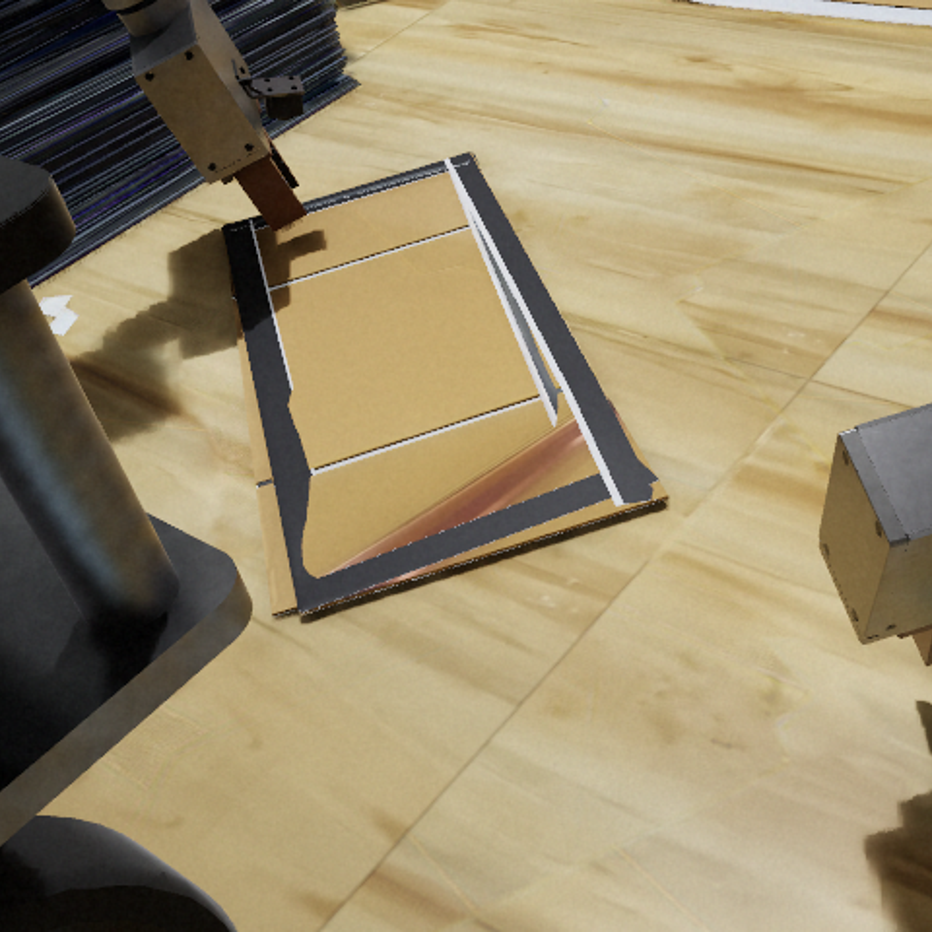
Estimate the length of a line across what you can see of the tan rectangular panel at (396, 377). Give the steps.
Physical span ≈ 19.1 cm
Edges: (260, 421), (566, 324)
Span in pixels = √((566 − 260)² + (421 − 324)²) = 321 px
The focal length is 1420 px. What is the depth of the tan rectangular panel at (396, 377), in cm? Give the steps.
Depth = focal length × physical span ÷ span in pixels = 1420 × 19.1 ÷ 321 = 84.5 cm
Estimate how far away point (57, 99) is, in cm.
104.4
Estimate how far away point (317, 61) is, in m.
1.19
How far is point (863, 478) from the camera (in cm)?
44.9
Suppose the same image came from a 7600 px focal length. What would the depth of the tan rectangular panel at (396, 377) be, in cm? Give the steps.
Depth = focal length × physical span ÷ span in pixels = 7600 × 19.1 ÷ 321 = 452.2 cm
